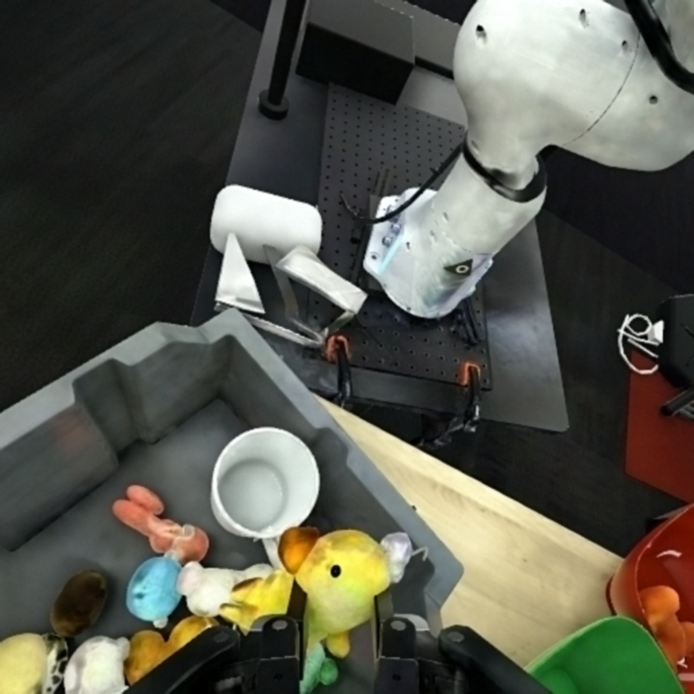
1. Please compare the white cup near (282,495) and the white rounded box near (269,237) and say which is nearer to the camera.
white cup
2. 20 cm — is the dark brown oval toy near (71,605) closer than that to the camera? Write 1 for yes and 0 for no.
0
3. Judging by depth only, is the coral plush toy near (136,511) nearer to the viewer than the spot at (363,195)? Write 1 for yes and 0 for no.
1
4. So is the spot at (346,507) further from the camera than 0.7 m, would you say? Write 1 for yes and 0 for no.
0
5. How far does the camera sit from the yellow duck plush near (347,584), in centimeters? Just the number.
17.2
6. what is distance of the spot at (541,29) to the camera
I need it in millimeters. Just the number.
350
